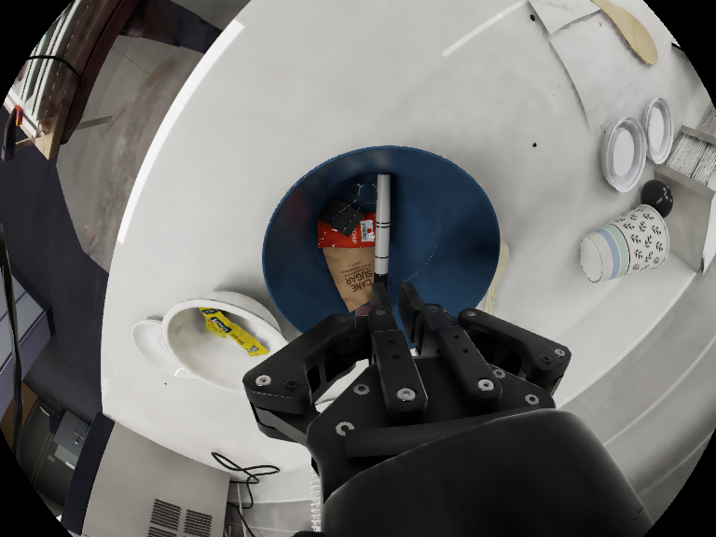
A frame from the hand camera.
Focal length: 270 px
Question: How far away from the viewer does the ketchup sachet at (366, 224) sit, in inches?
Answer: 9.0 in

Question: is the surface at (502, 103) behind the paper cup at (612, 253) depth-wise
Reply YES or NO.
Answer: NO

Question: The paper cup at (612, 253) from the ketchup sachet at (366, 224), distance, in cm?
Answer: 28.4 cm

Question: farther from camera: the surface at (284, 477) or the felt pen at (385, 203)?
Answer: The surface at (284, 477)

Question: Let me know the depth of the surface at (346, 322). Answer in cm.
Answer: 11.8 cm

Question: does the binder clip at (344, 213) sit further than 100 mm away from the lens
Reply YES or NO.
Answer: YES

